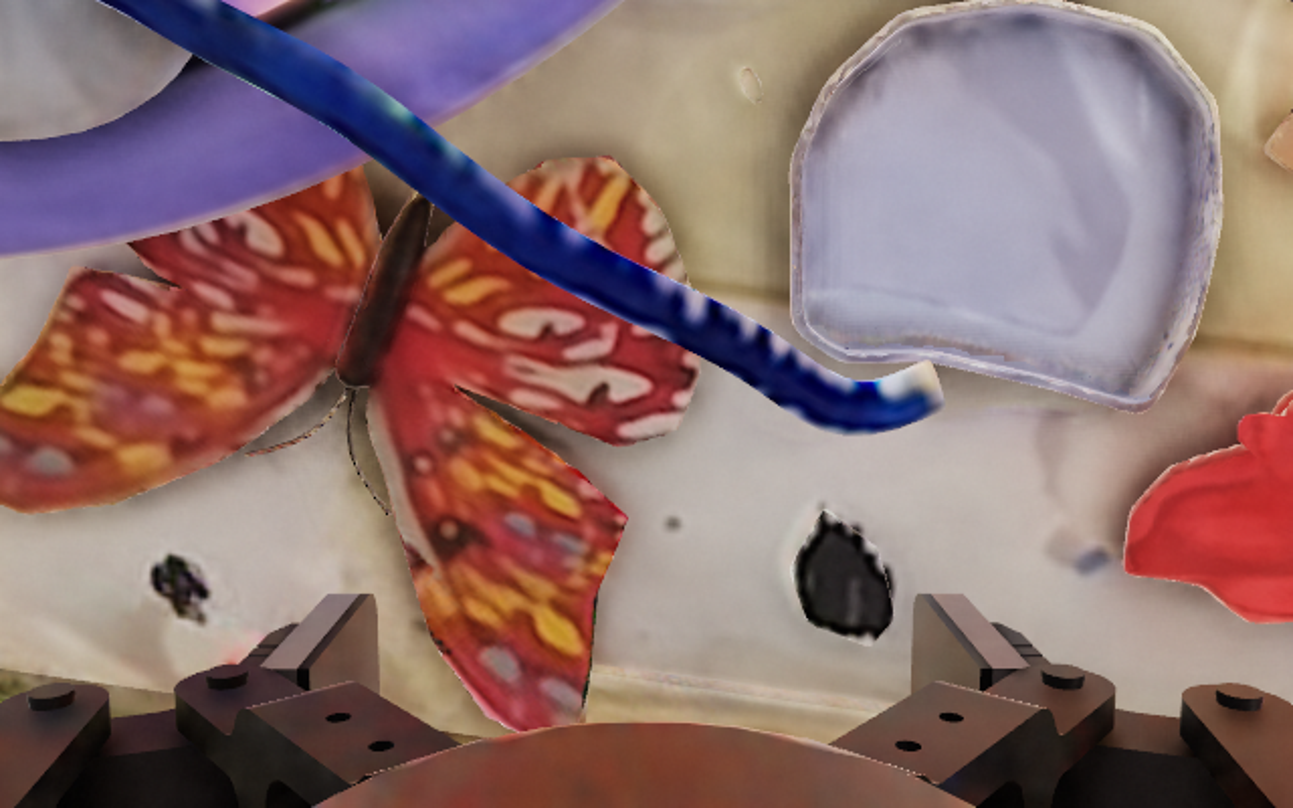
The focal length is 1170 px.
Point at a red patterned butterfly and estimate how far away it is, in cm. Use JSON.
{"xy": [263, 320], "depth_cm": 26.0}
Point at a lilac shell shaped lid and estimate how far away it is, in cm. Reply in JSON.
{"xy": [1098, 235], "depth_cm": 24.7}
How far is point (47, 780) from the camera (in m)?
0.118
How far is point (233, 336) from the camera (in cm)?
26.1
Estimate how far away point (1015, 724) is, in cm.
11.6
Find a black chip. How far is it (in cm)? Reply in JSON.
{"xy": [843, 564], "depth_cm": 26.2}
